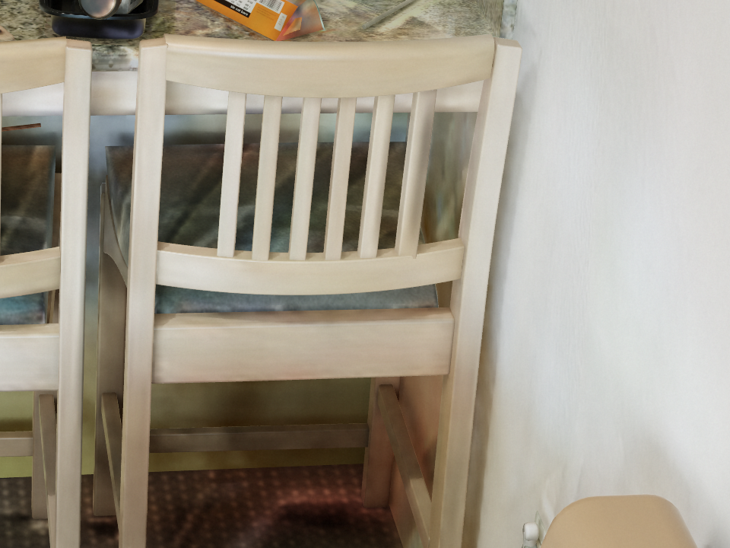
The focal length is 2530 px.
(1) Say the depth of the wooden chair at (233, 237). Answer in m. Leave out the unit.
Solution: 3.21
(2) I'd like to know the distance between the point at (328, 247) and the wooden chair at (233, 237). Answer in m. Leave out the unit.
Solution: 0.12
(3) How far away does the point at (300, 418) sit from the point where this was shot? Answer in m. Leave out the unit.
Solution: 4.08
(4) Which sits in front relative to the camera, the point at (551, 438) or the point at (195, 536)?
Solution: point at (551, 438)
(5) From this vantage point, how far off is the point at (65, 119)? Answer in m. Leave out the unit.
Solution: 3.08
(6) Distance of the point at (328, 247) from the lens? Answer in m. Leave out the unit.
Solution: 3.23
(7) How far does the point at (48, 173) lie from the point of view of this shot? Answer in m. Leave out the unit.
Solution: 3.61
